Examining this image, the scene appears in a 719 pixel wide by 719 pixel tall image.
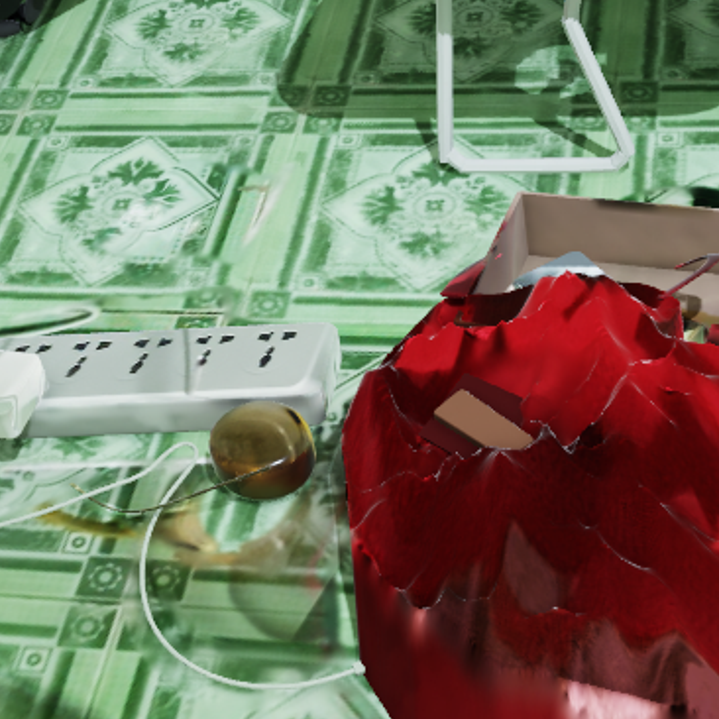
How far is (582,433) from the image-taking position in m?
1.265

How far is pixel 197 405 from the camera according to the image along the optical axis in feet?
4.715

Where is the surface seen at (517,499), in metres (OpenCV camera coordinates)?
(0.111, 0.099, 1.221)

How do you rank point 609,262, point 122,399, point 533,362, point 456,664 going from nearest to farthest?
1. point 456,664
2. point 533,362
3. point 122,399
4. point 609,262

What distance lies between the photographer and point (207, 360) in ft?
4.813

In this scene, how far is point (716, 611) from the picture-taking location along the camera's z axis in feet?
3.849

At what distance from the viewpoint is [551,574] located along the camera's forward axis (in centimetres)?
119.8

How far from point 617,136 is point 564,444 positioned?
427 millimetres

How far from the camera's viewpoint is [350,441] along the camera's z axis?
1331mm

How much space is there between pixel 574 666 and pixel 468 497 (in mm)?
147

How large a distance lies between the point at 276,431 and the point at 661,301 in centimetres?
32.3

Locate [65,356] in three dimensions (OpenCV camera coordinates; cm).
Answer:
(-25.7, -0.2, 149.4)

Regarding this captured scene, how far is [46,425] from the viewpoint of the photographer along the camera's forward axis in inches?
57.75

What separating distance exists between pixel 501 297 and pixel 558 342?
9.0 centimetres

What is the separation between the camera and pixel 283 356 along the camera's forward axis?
1458 millimetres

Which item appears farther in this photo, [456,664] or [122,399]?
[122,399]

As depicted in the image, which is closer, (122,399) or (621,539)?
(621,539)
